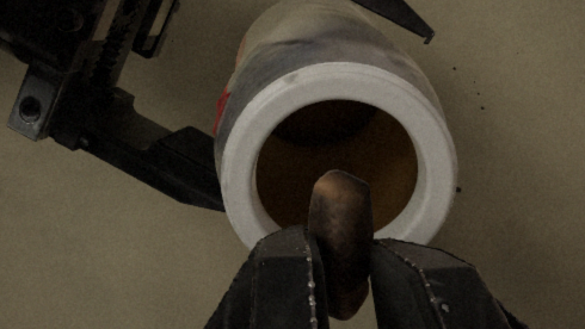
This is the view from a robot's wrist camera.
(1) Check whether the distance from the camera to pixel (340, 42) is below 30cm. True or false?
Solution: True
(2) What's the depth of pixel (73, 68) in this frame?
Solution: 17.0cm
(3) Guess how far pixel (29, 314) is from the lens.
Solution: 25.3cm
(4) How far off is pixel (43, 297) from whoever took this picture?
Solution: 25.5cm
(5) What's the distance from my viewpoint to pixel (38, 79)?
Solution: 18.1cm
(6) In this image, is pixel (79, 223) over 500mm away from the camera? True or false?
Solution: False
